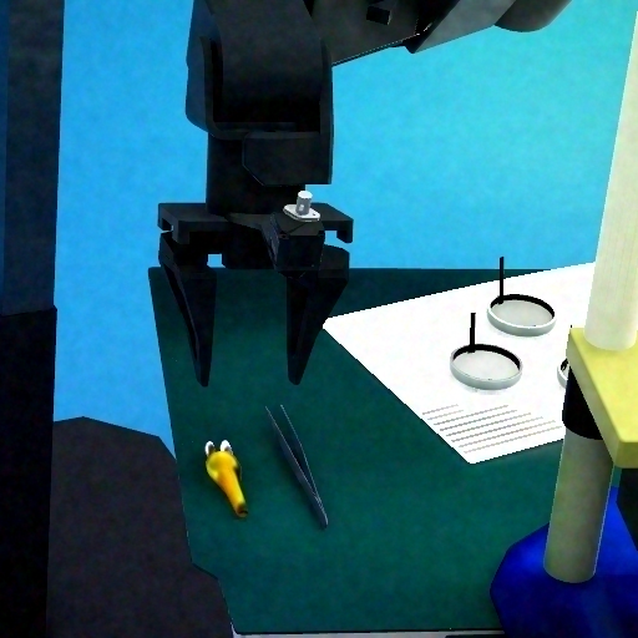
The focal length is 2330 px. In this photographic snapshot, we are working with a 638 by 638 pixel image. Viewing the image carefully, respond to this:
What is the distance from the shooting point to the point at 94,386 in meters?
2.962

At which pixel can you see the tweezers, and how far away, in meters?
(310, 495), 1.368 meters

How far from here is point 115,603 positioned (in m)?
2.189

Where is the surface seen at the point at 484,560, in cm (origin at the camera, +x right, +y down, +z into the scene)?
(9.5, 13.8, 133.6)

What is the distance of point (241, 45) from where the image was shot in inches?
50.73

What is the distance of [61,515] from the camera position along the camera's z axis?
7.561ft

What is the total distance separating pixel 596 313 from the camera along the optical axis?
1.228 m

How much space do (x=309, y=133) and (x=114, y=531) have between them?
1050mm

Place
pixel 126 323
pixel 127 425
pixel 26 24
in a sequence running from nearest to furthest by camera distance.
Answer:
pixel 26 24 → pixel 127 425 → pixel 126 323

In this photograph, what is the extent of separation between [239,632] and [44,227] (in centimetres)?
72.5

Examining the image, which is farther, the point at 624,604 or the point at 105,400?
the point at 105,400

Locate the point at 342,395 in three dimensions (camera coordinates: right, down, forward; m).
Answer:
(0.015, 0.049, 1.477)

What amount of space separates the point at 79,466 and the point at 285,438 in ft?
3.220

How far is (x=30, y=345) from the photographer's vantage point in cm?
196.6

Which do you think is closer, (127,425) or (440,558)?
(440,558)

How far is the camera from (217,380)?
1480 millimetres

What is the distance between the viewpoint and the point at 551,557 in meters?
1.308

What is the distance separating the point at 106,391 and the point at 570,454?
68.15 inches

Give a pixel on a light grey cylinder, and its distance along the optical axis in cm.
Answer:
[577,520], 128.7 cm
